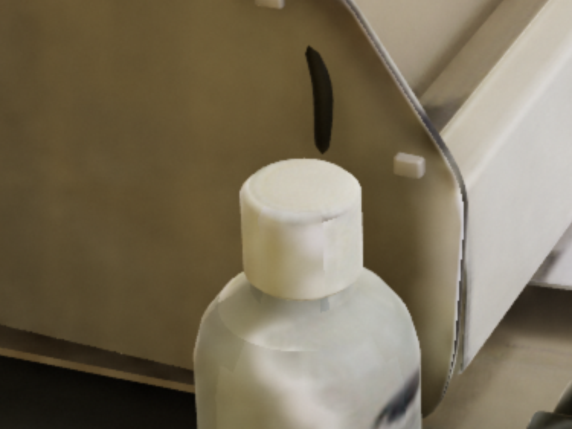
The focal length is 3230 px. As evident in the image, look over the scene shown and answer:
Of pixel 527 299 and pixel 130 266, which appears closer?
pixel 130 266

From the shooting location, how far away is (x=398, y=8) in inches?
26.94

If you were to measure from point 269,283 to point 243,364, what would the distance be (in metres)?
0.015

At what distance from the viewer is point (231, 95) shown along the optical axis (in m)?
0.645

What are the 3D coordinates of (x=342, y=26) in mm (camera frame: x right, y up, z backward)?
(11, 36, -625)

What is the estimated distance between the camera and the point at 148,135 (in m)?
0.659

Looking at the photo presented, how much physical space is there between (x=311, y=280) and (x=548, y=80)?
0.406ft

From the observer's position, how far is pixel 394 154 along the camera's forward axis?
0.635 meters

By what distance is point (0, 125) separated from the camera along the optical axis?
675mm

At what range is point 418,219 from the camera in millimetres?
640

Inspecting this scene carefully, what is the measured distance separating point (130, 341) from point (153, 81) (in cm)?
6.6

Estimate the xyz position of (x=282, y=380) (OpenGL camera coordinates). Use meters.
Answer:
(-0.001, -0.029, -0.570)

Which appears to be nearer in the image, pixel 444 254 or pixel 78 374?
pixel 444 254

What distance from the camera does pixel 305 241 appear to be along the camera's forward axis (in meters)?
0.564

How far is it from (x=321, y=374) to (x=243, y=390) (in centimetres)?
1.5

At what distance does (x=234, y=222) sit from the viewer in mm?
661

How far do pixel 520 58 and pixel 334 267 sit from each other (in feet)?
0.409

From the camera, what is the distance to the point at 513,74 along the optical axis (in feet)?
2.209

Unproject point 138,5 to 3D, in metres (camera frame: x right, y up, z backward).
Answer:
(-0.029, 0.042, -0.644)

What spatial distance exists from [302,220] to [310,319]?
0.020m
